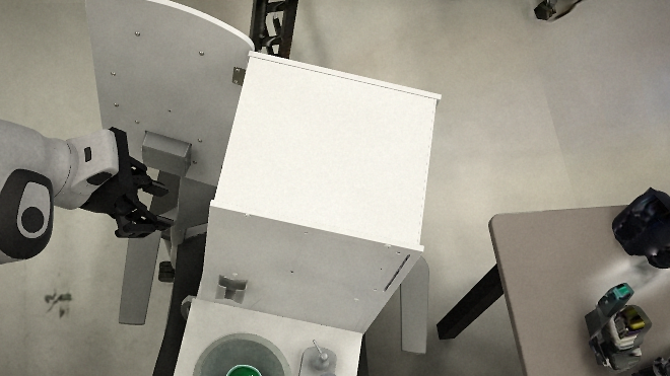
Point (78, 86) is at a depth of 2.56 m.
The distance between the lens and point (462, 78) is 2.82 m.
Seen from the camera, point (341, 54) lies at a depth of 2.78 m.
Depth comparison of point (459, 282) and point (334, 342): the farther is point (459, 282).
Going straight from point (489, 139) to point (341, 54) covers 0.56 m.
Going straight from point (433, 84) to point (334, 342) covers 1.51 m.
